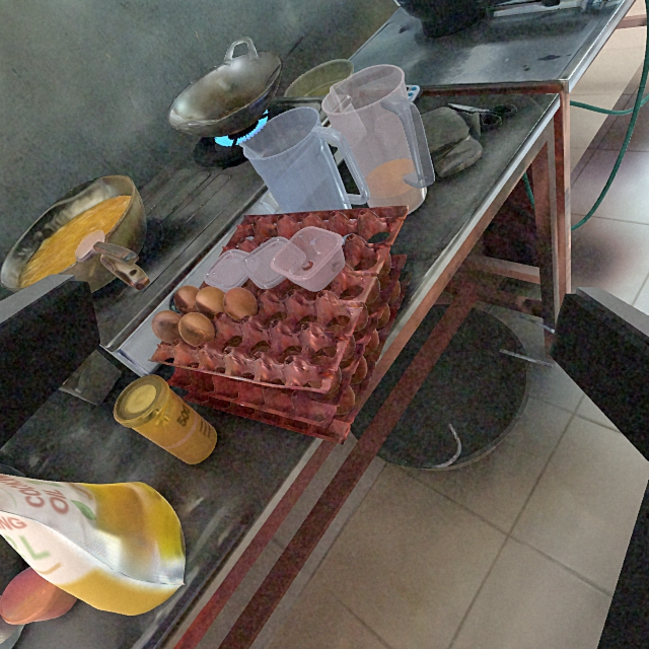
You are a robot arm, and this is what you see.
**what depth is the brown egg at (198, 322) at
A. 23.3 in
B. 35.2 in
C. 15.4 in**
A

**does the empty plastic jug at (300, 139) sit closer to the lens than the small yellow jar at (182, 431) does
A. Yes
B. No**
B

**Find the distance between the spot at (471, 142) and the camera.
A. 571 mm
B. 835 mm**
B

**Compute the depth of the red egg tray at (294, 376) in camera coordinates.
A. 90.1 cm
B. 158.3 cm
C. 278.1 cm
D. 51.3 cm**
D

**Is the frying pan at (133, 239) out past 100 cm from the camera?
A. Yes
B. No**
B

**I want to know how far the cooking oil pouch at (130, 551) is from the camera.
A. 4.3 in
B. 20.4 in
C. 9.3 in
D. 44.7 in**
B

